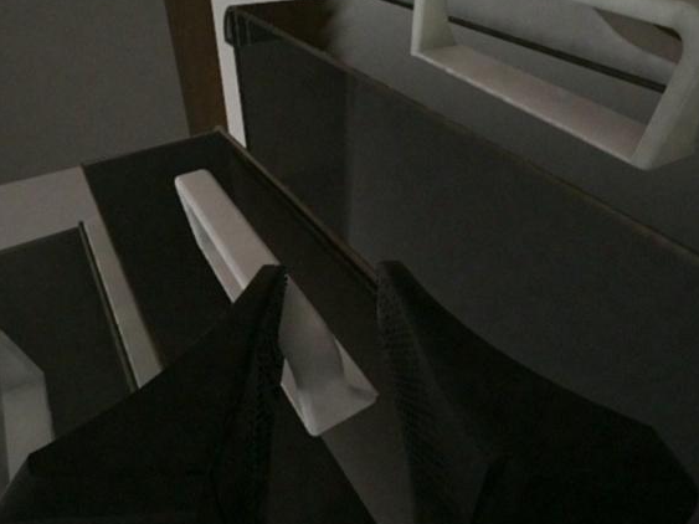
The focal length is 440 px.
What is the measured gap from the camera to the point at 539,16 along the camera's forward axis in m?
0.184

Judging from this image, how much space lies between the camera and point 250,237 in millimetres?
125

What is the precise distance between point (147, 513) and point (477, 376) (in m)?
0.044

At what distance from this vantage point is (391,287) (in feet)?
0.311

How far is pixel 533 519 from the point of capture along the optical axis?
4.6cm

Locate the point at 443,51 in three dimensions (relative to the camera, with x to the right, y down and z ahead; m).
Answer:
(0.036, -0.080, 0.168)

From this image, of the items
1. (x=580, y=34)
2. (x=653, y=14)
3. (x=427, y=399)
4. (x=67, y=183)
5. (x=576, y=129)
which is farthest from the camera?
(x=67, y=183)

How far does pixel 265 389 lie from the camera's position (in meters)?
0.084

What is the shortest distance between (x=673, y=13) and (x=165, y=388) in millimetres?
119

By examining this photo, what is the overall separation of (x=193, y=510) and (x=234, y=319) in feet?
0.143

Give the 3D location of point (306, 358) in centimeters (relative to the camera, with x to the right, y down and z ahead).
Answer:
(-1.0, 2.2, 9.8)

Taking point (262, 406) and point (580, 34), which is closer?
point (262, 406)

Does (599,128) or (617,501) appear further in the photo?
(599,128)

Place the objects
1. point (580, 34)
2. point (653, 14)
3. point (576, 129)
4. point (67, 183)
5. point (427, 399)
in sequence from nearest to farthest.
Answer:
1. point (427, 399)
2. point (653, 14)
3. point (576, 129)
4. point (580, 34)
5. point (67, 183)

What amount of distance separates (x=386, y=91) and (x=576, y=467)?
12.6cm

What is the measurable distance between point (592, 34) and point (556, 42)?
0.049ft

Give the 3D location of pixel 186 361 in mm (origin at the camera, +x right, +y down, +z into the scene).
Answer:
(-25, 16, 67)

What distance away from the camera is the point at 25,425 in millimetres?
153

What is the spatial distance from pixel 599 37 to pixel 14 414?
0.259 meters

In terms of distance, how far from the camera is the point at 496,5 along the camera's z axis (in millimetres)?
199

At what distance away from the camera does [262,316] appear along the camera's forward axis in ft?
0.271

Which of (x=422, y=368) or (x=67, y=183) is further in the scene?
(x=67, y=183)

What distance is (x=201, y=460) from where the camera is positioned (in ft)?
0.144
